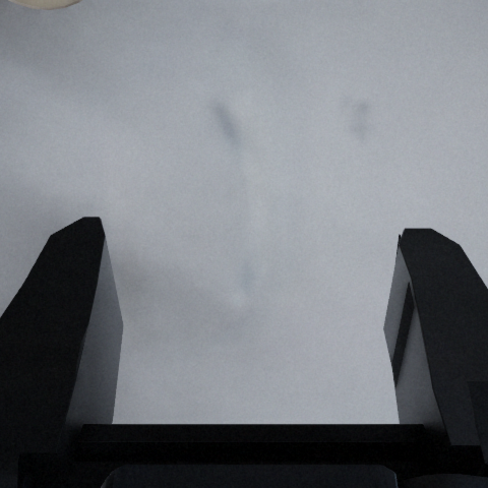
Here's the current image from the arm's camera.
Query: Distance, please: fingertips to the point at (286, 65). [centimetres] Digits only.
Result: 7.5
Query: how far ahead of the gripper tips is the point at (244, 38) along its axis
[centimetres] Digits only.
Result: 7.3
